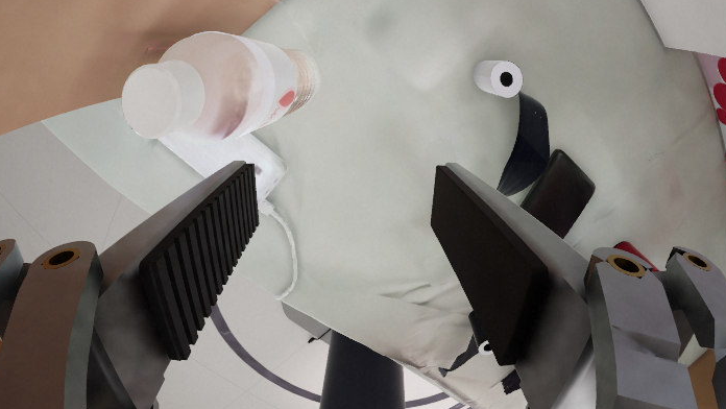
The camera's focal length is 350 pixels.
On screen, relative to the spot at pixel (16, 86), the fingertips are lower.
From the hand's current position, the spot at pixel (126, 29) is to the left.
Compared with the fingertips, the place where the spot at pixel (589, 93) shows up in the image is higher.
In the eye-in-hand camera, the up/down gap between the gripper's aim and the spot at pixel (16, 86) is 5.3 cm up.
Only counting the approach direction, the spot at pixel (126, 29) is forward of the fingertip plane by 6.9 cm.
